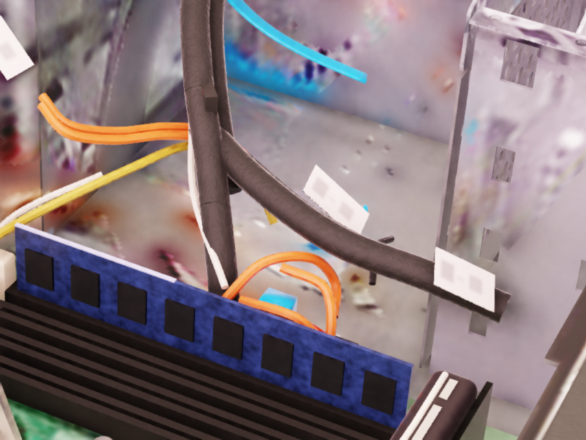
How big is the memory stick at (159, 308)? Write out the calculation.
Actual size: about 13.5 cm
Edges: (15, 256), (409, 398)
Apparent size = sqrt((409 - 15)^2 + (398 - 256)^2) = 419 px
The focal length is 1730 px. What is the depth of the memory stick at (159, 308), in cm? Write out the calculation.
Depth = focal length * actual size / apparent size = 1730 * 13.5 / 419 = 55.7 cm
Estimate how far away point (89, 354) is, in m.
0.537
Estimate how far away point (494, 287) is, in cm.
51.7
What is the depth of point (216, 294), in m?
0.523
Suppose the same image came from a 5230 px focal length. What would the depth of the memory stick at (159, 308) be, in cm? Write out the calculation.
Depth = focal length * actual size / apparent size = 5230 * 13.5 / 419 = 168.5 cm
